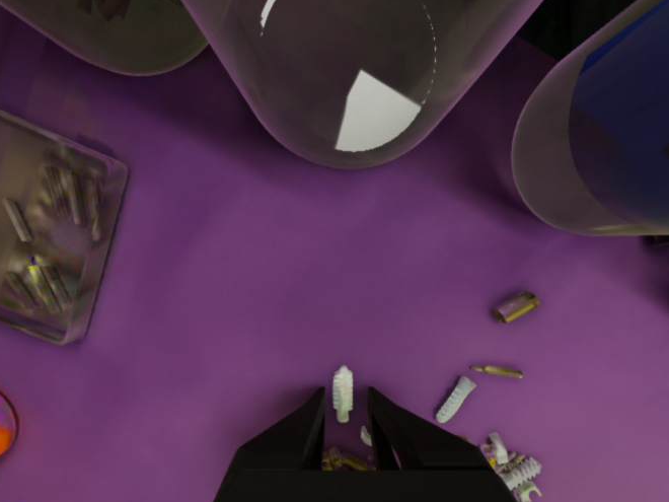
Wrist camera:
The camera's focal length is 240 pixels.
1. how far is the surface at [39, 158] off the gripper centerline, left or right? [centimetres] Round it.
Left 16 centimetres
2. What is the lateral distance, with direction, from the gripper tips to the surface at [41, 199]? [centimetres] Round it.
Left 16 centimetres
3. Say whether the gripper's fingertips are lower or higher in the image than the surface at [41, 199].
Lower
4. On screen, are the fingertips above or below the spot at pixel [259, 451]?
Above
